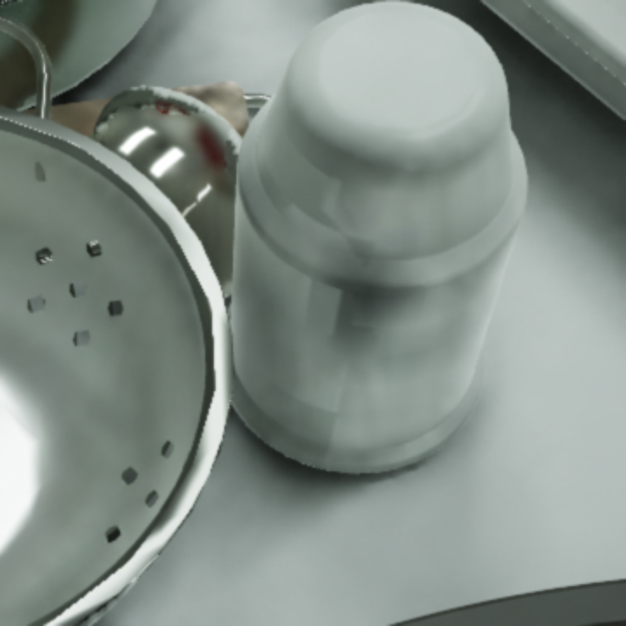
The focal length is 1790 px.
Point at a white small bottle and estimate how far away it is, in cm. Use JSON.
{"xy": [414, 134], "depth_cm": 22.5}
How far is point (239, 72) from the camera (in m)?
0.326
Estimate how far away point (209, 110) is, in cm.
29.3
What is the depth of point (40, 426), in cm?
27.5
